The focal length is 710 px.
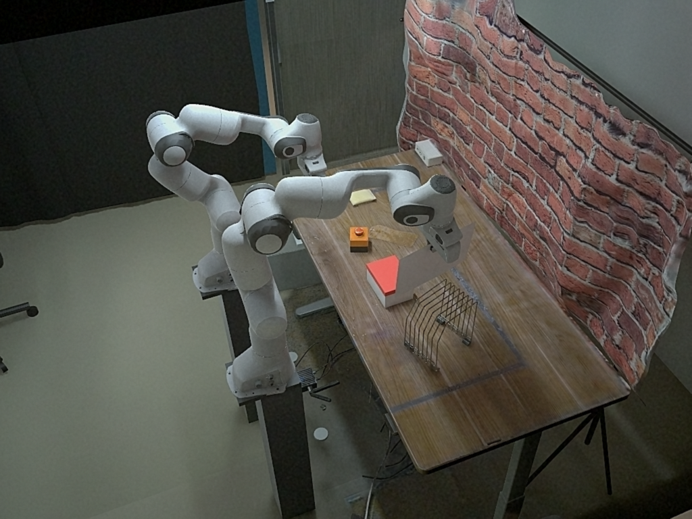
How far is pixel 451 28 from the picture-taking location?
2736 millimetres

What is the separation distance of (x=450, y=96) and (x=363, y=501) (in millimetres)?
1715

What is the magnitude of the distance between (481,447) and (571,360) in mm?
466

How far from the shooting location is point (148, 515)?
2916 mm

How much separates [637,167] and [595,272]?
445 millimetres

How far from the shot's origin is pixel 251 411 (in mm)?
3168

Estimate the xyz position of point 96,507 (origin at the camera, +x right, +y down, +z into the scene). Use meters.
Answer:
(-1.035, 1.027, 2.950)

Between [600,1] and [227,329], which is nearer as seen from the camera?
[227,329]

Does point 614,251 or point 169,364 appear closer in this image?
point 614,251

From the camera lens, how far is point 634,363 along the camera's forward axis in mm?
2226

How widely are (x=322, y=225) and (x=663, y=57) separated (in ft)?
5.064

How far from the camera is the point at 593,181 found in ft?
6.975

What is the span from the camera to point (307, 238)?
281.9 cm

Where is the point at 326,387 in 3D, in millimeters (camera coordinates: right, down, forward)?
(-79, 526, 2924)

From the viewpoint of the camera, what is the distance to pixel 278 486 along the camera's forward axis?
8.845 ft

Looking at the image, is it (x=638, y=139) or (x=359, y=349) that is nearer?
(x=638, y=139)

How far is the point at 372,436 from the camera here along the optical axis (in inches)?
124.33

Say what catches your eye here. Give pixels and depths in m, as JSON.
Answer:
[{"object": "orange block", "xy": [362, 237], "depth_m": 2.720}, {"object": "wire file holder", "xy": [436, 367], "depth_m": 2.312}, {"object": "brownish clear adhesive wrap", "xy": [409, 239], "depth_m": 2.800}, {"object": "white box", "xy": [426, 149], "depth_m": 3.155}]
